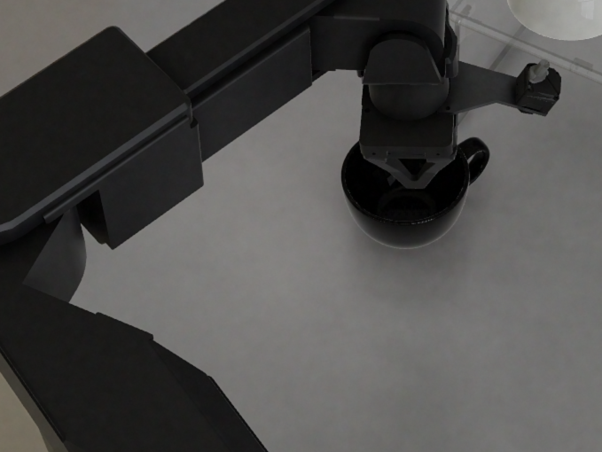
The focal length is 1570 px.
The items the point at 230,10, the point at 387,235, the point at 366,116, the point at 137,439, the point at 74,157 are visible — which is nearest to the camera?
the point at 137,439

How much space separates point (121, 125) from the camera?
0.930 metres

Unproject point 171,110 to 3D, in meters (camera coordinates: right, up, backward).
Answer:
(-0.077, 0.069, -0.936)

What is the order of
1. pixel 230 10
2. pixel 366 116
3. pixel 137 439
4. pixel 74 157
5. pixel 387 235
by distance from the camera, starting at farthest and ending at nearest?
pixel 387 235 > pixel 366 116 > pixel 230 10 > pixel 74 157 > pixel 137 439

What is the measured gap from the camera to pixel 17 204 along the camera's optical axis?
0.903 m

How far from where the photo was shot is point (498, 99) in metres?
1.097

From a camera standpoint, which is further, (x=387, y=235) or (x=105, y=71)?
(x=387, y=235)

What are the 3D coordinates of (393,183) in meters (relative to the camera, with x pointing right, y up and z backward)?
(0.079, 0.036, -1.344)

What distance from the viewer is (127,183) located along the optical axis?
94.7cm

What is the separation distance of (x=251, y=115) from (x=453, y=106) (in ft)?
0.516

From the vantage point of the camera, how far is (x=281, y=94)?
103.4cm

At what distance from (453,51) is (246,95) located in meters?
0.155

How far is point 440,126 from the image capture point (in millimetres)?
1094

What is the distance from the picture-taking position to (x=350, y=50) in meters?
1.039

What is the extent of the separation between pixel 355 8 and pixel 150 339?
272mm

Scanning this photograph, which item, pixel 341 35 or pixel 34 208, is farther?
pixel 341 35

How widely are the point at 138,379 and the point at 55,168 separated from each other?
13.8cm

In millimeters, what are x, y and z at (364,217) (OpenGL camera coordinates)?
(52, 7, -1265)

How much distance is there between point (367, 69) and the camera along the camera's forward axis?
104.1 centimetres

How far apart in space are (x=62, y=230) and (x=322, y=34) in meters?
0.224

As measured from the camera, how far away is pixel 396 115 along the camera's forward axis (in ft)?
3.601

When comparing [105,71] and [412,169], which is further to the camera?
[412,169]

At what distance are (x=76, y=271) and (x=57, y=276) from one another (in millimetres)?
31
